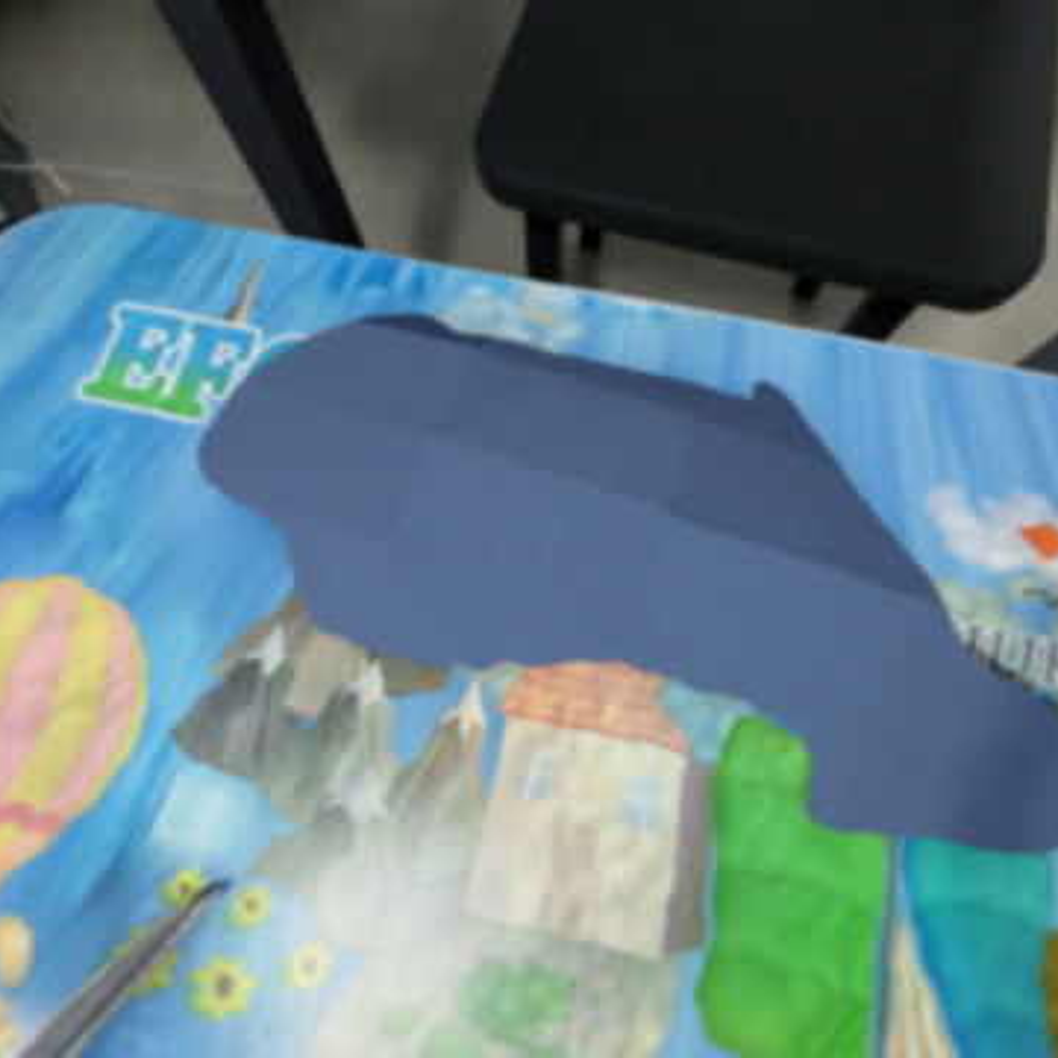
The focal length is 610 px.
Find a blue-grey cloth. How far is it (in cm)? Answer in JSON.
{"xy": [418, 559], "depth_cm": 20.1}
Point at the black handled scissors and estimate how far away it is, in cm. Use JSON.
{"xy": [86, 1018], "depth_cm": 17.7}
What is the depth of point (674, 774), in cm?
20.3
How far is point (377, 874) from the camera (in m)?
0.195
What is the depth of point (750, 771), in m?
0.204
